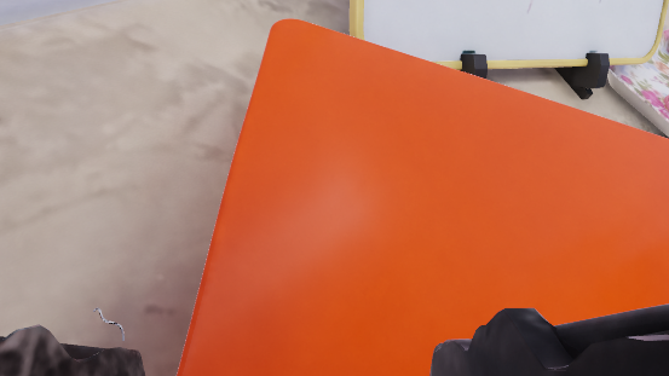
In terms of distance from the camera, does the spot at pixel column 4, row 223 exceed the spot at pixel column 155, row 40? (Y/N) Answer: N
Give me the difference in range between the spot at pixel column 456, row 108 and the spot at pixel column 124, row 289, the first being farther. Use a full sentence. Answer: Measured from the camera, the spot at pixel column 456, row 108 sits behind the spot at pixel column 124, row 289 by 35 millimeters.
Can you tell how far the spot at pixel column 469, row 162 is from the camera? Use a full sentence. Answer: Judging by eye, the spot at pixel column 469, row 162 is 219 millimeters from the camera.
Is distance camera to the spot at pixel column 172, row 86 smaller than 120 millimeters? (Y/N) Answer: N
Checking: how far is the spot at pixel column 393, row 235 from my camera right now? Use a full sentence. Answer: From the lens, the spot at pixel column 393, row 235 is about 181 millimeters away.
